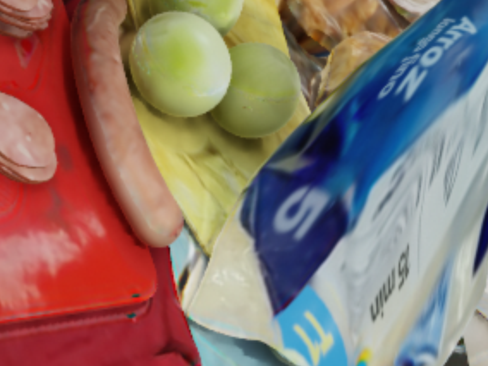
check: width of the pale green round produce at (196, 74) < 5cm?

no

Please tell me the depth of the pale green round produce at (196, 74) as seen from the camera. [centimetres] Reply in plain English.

52.9cm or so.

